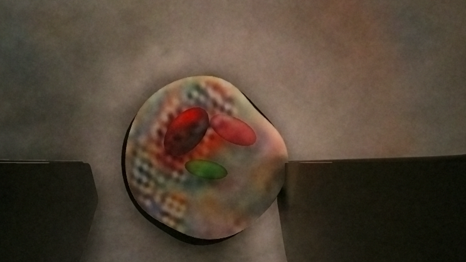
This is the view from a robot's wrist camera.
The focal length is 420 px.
<question>State the distance between the gripper fingertips and the surface at x=414, y=59.</question>
<answer>~5.9 centimetres</answer>
<question>From the tips of the fingers, how far is it to the surface at x=396, y=52?</question>
<answer>~5.7 centimetres</answer>
<question>I need to line up with the surface at x=118, y=168. How far sideways?</question>
<answer>1.9 centimetres left</answer>
